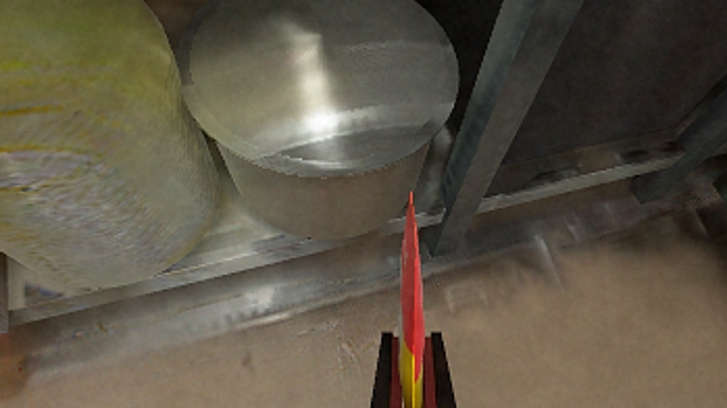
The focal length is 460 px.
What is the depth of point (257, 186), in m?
0.436
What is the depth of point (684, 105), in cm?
60.6
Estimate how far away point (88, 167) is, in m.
0.321
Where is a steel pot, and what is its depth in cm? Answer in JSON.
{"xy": [326, 80], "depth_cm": 38.6}
